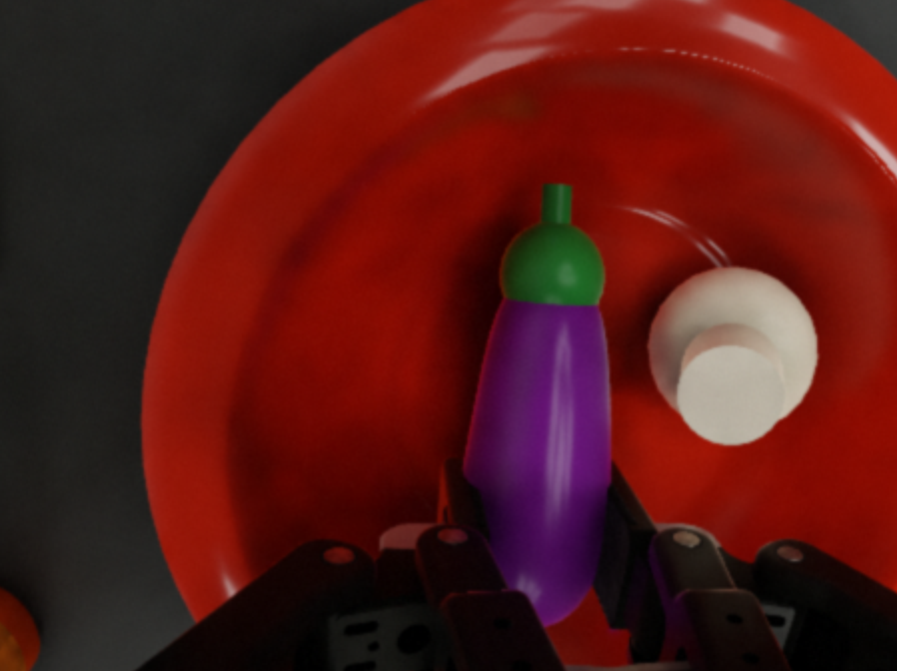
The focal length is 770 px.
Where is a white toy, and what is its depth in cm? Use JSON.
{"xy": [748, 344], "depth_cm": 13.6}
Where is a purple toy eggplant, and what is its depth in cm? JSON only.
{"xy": [526, 414], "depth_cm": 14.0}
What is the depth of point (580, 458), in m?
0.141
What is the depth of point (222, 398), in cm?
12.7
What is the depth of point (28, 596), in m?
0.201
